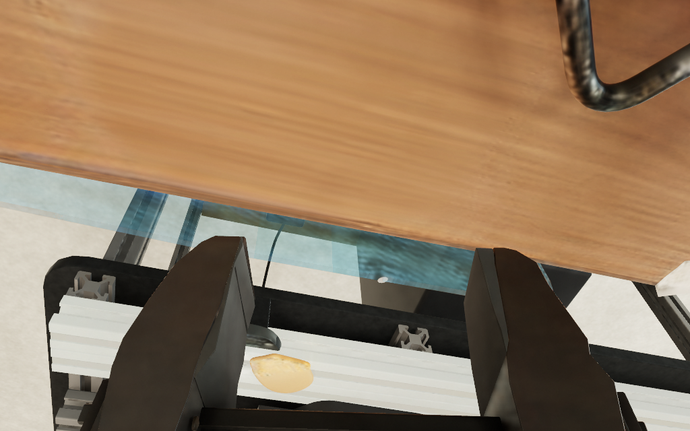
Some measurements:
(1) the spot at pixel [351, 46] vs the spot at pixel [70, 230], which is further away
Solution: spot at pixel [70, 230]
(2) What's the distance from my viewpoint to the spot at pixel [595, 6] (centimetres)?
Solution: 17.6
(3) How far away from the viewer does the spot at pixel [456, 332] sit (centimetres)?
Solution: 31.6
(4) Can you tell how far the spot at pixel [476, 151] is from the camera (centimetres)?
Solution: 20.8
